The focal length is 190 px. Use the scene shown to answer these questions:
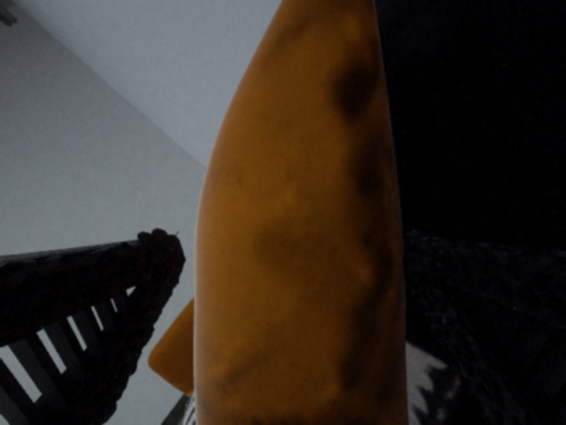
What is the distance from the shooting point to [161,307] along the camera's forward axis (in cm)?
6.9

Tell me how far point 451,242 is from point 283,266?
59mm

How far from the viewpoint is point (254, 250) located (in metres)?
0.093

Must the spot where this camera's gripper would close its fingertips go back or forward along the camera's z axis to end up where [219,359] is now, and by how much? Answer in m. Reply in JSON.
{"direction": "forward", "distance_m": 0.030}

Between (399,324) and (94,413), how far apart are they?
121 millimetres

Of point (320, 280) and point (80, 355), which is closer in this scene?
point (80, 355)

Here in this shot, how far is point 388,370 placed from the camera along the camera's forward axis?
0.313 ft

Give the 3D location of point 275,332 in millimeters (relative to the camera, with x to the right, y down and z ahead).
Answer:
(-3, 56, 89)

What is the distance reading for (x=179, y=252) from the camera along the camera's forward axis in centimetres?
7.9

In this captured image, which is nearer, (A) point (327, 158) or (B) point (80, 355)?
(B) point (80, 355)

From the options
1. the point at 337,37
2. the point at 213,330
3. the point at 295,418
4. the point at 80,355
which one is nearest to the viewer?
the point at 80,355

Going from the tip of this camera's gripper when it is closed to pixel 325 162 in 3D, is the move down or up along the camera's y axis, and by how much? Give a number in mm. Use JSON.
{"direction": "up", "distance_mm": 35}

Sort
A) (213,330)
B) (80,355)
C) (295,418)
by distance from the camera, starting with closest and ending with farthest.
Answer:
(80,355)
(295,418)
(213,330)

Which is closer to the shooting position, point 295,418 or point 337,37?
point 337,37

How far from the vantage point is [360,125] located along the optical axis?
0.073m

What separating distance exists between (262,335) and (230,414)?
0.054m

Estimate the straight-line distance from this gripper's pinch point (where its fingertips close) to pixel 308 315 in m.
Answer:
0.030

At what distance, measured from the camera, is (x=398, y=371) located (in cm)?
10.3

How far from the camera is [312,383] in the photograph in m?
0.085

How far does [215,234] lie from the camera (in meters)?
0.116

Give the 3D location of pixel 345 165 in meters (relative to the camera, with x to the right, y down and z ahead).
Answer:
(0.024, -0.018, 0.073)

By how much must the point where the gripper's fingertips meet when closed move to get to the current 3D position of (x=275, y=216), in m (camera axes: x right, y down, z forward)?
(-0.007, -0.014, 0.004)

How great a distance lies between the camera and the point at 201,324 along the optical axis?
131 millimetres

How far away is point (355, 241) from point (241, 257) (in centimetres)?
5.6

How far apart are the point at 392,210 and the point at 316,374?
8.1cm

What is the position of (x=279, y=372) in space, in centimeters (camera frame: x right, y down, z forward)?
(-0.2, 7.4, 9.0)

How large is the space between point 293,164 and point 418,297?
69 mm
